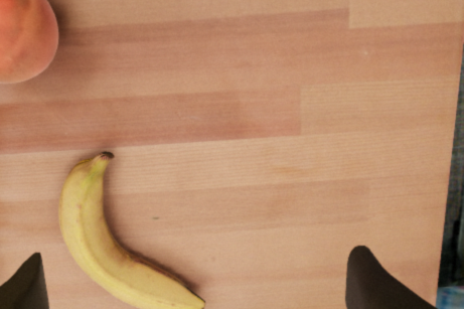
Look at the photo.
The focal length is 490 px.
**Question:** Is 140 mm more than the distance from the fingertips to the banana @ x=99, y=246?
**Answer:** no

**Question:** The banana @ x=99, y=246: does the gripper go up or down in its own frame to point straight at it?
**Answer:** down

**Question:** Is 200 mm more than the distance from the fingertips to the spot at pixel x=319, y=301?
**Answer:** no

